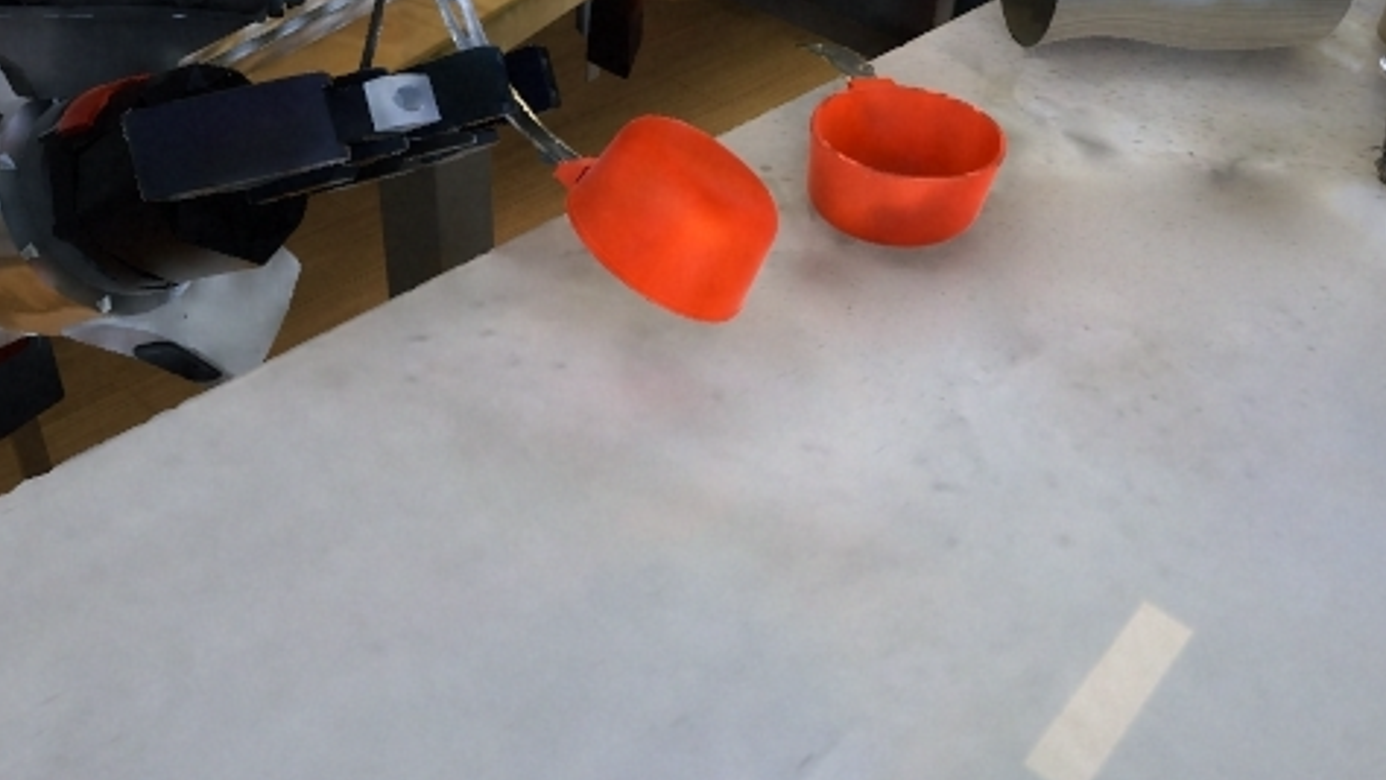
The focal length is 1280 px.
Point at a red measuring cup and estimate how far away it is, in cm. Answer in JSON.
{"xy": [717, 235], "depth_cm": 36.4}
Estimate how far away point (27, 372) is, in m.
0.784
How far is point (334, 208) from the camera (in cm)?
199.0
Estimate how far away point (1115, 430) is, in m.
0.412
